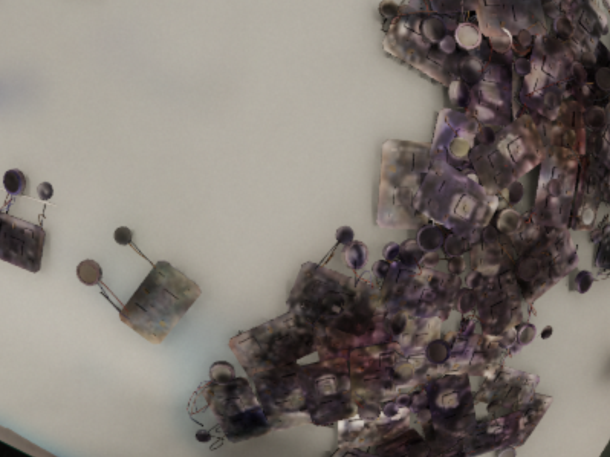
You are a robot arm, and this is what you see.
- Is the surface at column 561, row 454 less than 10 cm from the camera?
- No
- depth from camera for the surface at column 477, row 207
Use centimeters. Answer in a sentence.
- In camera coordinates, the surface at column 477, row 207 has a depth of 11.7 cm.
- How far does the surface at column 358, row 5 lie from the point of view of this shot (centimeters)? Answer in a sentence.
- The distance between the lens and the surface at column 358, row 5 is 10.8 cm.
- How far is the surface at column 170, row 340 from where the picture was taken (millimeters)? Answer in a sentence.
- Seen from the camera, the surface at column 170, row 340 lies at a depth of 126 mm.
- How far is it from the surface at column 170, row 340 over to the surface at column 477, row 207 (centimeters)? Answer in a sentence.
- A string stretched from the surface at column 170, row 340 to the surface at column 477, row 207 would measure 9.9 cm.
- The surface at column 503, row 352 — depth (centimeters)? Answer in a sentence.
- The depth of the surface at column 503, row 352 is 13.4 cm.
